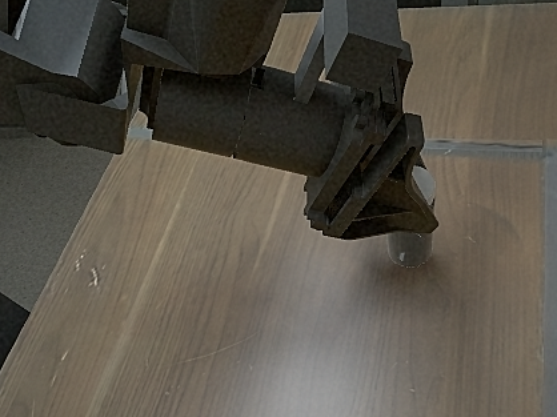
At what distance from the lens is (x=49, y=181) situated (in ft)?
6.358

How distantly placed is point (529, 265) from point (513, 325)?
0.055 meters

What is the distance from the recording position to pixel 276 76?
29.7 centimetres

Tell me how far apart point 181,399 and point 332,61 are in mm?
302

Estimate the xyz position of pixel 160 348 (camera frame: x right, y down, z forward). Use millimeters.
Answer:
(-104, 124, 441)

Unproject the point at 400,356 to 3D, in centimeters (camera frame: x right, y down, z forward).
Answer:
(9.5, 11.6, 39.2)

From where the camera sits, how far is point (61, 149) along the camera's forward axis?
6.668 feet

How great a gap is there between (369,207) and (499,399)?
0.170m

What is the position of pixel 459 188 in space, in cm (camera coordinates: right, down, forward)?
(16.4, -1.6, 47.3)

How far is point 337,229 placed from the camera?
33.5 cm

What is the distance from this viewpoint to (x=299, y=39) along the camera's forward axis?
654mm

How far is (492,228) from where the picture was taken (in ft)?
1.448

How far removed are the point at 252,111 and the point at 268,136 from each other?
0.65 inches

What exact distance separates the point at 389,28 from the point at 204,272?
0.309 metres

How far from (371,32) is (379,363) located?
0.261 m

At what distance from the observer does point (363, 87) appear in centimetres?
23.9

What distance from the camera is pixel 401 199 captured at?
0.337 m

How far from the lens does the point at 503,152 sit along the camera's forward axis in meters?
0.486
